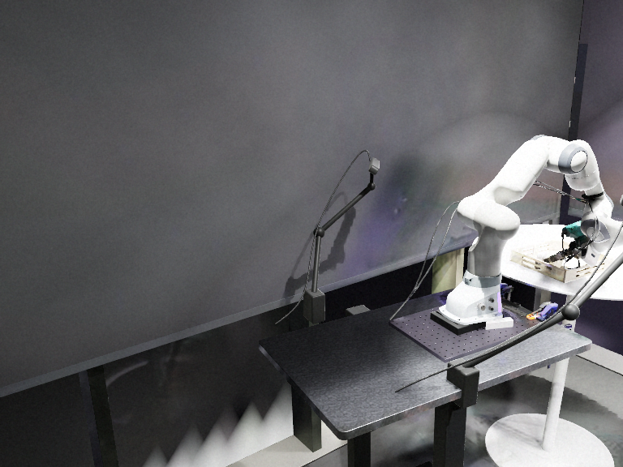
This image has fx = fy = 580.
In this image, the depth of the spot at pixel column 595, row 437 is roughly 10 ft.
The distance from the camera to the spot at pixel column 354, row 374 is 6 ft.
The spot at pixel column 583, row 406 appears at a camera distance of 11 ft.
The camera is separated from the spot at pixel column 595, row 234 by 7 ft.
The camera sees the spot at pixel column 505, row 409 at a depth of 11 ft.
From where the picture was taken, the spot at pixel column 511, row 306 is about 7 ft away.
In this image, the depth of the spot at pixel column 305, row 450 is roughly 10 ft.
